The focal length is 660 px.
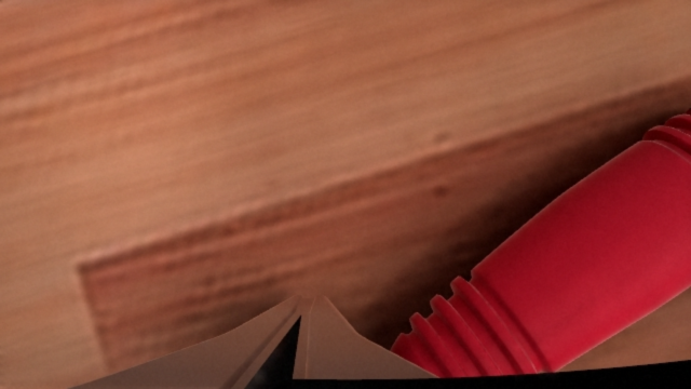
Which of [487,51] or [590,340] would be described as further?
[487,51]

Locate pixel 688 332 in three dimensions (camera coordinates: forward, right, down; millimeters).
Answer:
(118, 61, 24)

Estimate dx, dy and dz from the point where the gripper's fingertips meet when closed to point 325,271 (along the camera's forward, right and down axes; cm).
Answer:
(0.7, 0.3, -0.7)

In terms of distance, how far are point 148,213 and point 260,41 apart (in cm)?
3.8

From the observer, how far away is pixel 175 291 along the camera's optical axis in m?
0.12

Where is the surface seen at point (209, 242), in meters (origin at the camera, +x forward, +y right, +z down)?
(0.119, -0.024, 0.009)

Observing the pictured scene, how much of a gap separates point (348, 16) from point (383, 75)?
0.01m

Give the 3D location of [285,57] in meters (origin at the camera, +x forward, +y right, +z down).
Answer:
(0.125, -0.011, -0.026)

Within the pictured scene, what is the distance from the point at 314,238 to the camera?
0.12 m

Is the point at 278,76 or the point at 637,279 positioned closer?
the point at 637,279

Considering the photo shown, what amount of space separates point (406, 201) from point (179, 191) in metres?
0.04

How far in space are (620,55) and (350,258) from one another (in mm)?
64

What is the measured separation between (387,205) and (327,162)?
1.3 cm

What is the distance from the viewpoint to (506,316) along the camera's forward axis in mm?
99

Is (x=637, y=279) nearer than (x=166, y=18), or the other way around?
(x=637, y=279)

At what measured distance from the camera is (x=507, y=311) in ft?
0.33

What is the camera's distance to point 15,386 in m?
0.12

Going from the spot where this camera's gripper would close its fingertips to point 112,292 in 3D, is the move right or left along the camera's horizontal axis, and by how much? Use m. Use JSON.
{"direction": "left", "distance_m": 0.035}

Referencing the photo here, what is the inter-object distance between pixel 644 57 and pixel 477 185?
0.133 ft

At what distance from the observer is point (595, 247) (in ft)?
0.32

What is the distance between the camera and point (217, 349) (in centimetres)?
6.3

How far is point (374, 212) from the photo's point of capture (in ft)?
0.40

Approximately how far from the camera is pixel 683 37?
0.414 ft

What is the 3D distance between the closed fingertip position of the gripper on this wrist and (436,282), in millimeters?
24
